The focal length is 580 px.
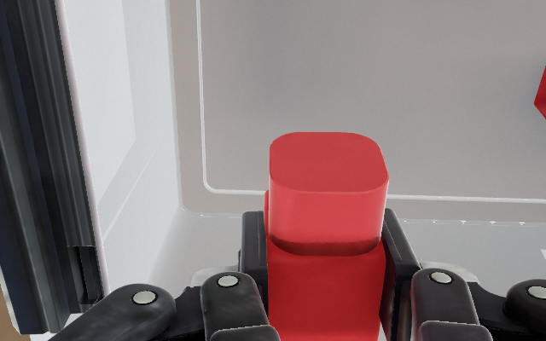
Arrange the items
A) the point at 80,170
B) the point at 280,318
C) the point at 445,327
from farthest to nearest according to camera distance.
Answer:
the point at 80,170 > the point at 280,318 > the point at 445,327

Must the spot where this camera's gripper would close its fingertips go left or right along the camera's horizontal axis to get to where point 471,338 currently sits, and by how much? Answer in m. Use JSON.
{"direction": "right", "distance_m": 0.020}

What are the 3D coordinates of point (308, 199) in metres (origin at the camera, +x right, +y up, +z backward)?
(0.008, -0.007, -0.134)

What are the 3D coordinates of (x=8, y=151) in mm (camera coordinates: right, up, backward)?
(-75, 5, -166)

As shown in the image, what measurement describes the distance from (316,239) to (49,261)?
10.0cm

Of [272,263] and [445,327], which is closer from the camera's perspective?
[445,327]

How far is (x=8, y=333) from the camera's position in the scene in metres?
0.473

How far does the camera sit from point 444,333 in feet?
0.322

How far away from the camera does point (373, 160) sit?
145mm

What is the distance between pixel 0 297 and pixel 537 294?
433mm

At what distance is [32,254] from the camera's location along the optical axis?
186 millimetres

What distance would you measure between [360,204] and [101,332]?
0.063 metres

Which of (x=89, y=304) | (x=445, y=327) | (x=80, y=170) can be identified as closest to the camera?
(x=445, y=327)

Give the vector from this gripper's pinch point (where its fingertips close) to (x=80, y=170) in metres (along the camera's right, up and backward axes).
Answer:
(-0.073, 0.020, -0.011)

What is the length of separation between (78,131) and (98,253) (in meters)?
0.048

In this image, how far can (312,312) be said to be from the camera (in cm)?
15.2

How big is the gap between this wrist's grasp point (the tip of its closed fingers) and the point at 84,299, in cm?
9.7

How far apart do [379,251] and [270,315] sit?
33mm

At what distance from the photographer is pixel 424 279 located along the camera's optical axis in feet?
0.401

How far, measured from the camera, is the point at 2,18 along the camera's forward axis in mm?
153

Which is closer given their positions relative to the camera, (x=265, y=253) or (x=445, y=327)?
(x=445, y=327)

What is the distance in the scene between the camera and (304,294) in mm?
148

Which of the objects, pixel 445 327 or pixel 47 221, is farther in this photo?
pixel 47 221

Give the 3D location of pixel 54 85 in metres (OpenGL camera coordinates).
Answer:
(-0.062, 0.024, -0.166)

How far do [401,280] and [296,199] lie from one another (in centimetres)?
3.0

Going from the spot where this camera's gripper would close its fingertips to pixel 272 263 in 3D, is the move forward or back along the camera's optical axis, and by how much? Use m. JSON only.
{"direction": "back", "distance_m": 0.028}

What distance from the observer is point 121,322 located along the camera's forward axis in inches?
4.25
